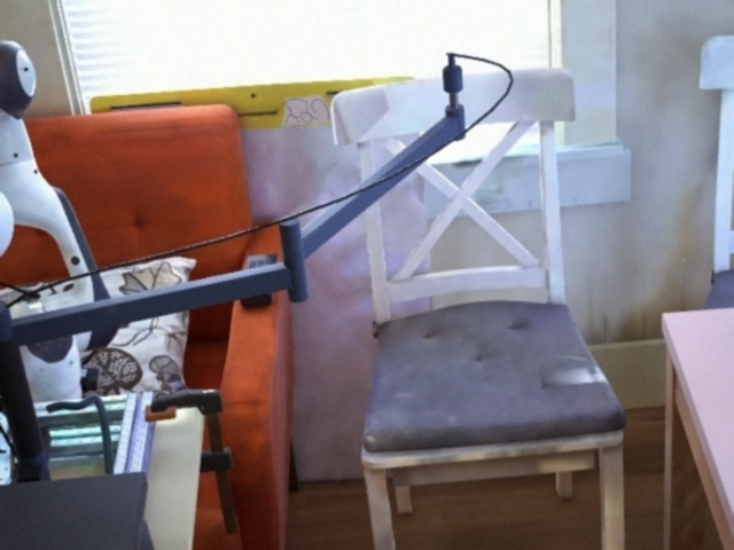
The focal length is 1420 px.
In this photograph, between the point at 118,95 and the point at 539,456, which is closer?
the point at 539,456

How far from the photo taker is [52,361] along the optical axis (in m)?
2.075

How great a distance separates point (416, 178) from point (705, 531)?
90.3cm

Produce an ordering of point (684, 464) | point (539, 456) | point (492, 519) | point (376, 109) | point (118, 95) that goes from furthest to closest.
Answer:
point (492, 519)
point (118, 95)
point (376, 109)
point (539, 456)
point (684, 464)

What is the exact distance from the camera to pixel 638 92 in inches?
109.97

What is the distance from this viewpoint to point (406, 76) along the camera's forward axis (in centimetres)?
266.9

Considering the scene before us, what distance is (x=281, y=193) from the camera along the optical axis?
2778 millimetres

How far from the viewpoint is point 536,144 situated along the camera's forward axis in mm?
2840

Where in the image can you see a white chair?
[545,97]

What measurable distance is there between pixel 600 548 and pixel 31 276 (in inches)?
48.00

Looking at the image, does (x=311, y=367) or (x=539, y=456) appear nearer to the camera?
(x=539, y=456)

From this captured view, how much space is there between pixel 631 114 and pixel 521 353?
1.946 ft

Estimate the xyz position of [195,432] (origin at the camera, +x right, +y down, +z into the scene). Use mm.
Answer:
(-243, 224, 2021)

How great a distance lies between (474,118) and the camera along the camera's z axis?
101.52 inches

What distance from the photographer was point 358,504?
2.982m

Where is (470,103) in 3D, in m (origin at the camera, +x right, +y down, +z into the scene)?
(0.187, -0.309, 2.571)

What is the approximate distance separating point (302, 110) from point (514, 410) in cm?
72.8

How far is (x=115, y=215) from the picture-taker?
264.3 centimetres

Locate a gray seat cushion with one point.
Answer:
(477, 355)
